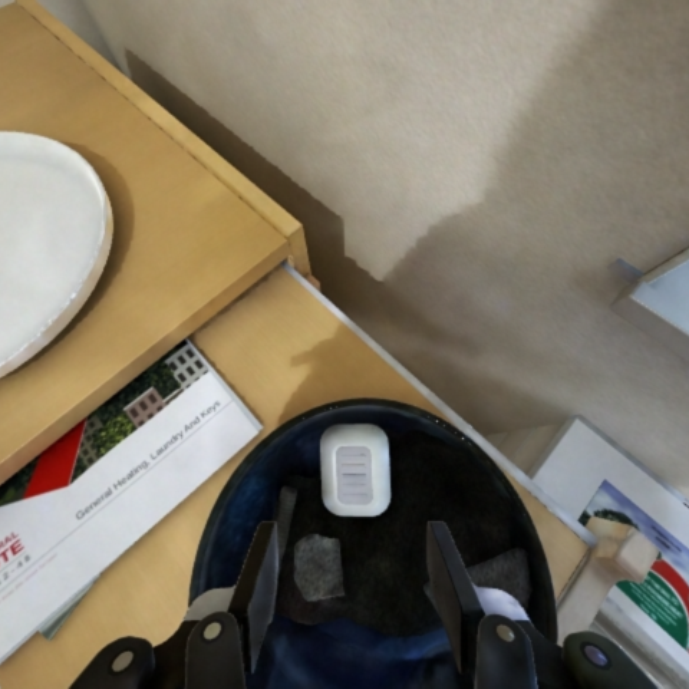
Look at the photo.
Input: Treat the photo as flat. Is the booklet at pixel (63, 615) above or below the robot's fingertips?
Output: below
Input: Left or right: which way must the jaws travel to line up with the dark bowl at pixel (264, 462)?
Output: left
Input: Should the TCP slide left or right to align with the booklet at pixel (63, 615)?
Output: left
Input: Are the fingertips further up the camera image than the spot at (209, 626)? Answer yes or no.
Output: yes
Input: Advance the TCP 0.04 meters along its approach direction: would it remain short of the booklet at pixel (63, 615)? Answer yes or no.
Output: yes
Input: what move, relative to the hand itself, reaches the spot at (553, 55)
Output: right 0.105 meters; up 0.224 meters; forward 0.058 meters
